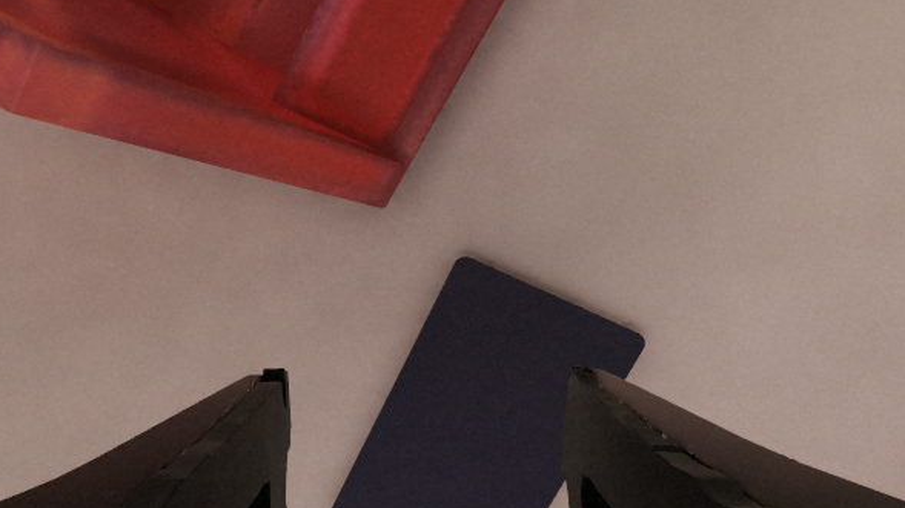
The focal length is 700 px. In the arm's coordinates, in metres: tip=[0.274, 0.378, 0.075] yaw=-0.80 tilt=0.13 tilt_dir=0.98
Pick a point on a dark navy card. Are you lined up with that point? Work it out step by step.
Dark navy card: pixel (467, 392)
Where the gripper would land: (431, 224)
Gap right in the image ≈ 0.010 m
Gap up in the image ≈ -0.046 m
Image right, in the arm's axes = (cos(yaw), sin(yaw)) = (cos(-0.80), sin(-0.80)) = (0.697, -0.717)
Image up, in the arm's axes = (-sin(yaw), cos(yaw)) = (0.717, 0.697)
Move = gap right · image right + gap up · image up = 0.010 · (0.697, -0.717) + (-0.046) · (0.717, 0.697) = (-0.026, -0.039) m
Target = tip + move = (0.274, 0.378) + (-0.026, -0.039) = (0.248, 0.339) m
Distance to move = √((-0.026)² + (-0.039)²) = 0.047 m
Lined up (within 0.02 m)? 0.047 ≥ 0.02, so no
